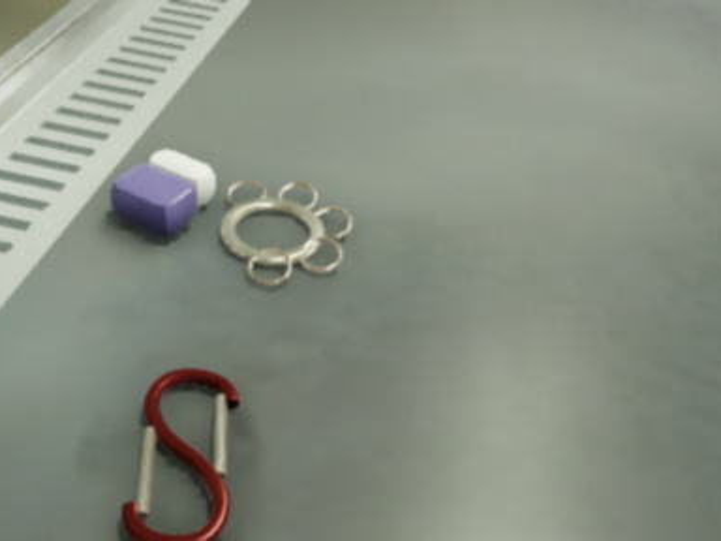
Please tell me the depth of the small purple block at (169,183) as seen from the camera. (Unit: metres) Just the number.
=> 0.25
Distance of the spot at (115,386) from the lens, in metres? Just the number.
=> 0.20
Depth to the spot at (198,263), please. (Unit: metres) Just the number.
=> 0.24
